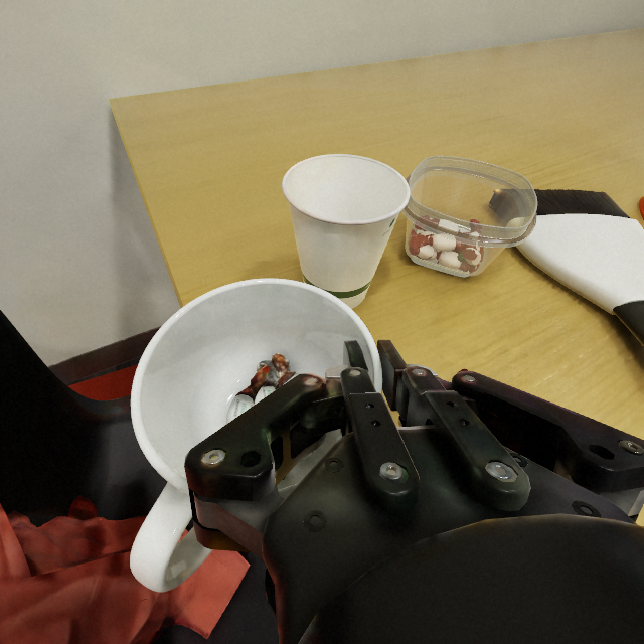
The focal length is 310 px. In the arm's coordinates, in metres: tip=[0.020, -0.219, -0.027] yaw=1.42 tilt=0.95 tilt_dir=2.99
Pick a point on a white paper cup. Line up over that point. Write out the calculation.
White paper cup: pixel (353, 236)
Going straight down, the gripper lands at: (355, 392)
Error right in the picture ≈ -0.003 m
Error up in the picture ≈ 0.080 m
Picture right, in the arm's axes = (cos(yaw), sin(yaw)) = (cos(1.42), sin(1.42)) = (0.150, 0.989)
Picture up, in the arm's axes = (-sin(yaw), cos(yaw)) = (-0.989, 0.150)
Move = error right × picture right + error up × picture up = -0.003 × (0.150, 0.989) + 0.080 × (-0.989, 0.150) = (-0.080, 0.009) m
Goal = tip + move = (0.020, -0.219) + (-0.080, 0.009) = (-0.060, -0.210) m
Distance to move = √((-0.080)² + 0.009²) = 0.081 m
Lined up to begin with (within 0.02 m)? 0.081 ≥ 0.02, so no
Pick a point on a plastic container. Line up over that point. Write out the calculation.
Plastic container: pixel (487, 196)
Going straight down, the gripper lands at: (355, 392)
Error right in the picture ≈ 0.155 m
Error up in the picture ≈ 0.208 m
Picture right, in the arm's axes = (cos(yaw), sin(yaw)) = (cos(1.42), sin(1.42)) = (0.150, 0.989)
Picture up, in the arm's axes = (-sin(yaw), cos(yaw)) = (-0.989, 0.150)
Move = error right × picture right + error up × picture up = 0.155 × (0.150, 0.989) + 0.208 × (-0.989, 0.150) = (-0.182, 0.184) m
Goal = tip + move = (0.020, -0.219) + (-0.182, 0.184) = (-0.162, -0.035) m
Distance to move = √((-0.182)² + 0.184²) = 0.259 m
Lined up to begin with (within 0.02 m)? 0.259 ≥ 0.02, so no
